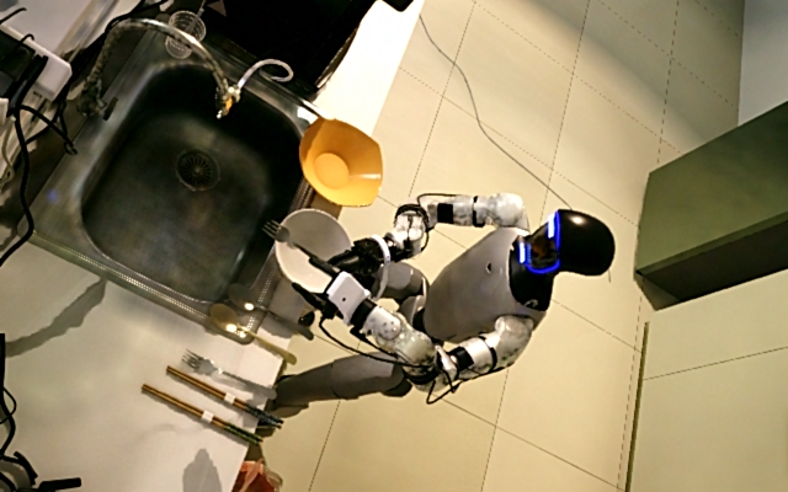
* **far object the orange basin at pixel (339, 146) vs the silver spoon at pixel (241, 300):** orange basin
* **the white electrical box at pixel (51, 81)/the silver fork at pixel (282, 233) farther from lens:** silver fork
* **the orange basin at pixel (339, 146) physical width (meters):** 0.20
